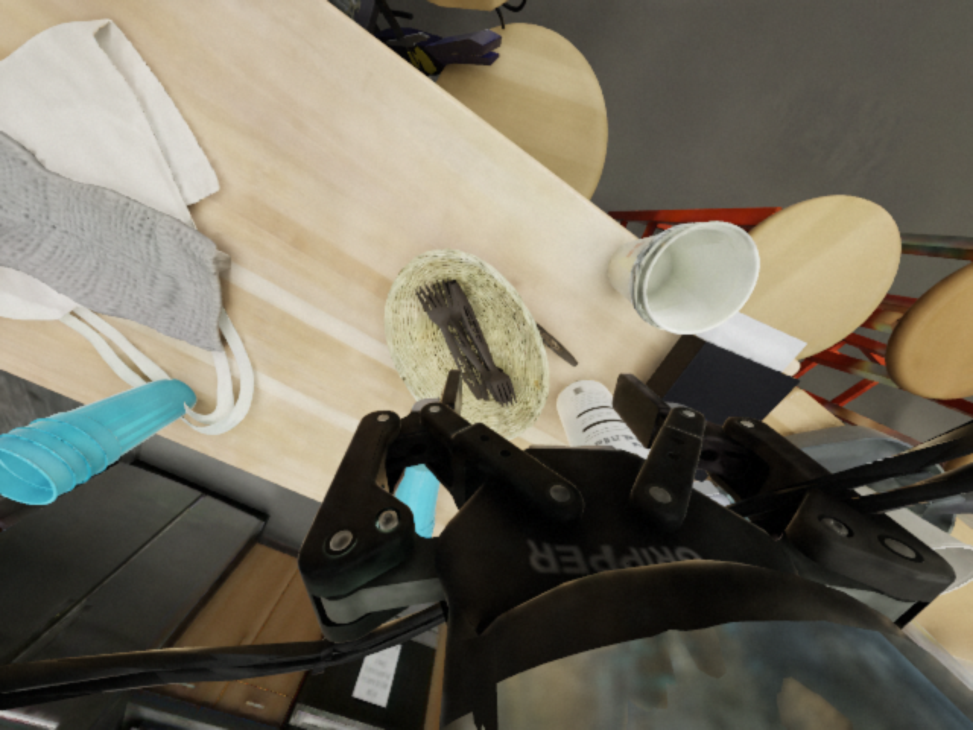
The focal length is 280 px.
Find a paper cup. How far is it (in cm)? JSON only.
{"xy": [719, 265], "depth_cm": 22.9}
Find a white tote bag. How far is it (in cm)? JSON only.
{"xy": [73, 90], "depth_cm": 25.1}
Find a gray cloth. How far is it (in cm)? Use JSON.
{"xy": [93, 250], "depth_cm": 30.5}
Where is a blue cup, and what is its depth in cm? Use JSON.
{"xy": [79, 469], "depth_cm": 28.7}
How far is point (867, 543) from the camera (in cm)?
6.4
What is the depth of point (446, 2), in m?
0.294
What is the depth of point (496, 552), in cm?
6.2
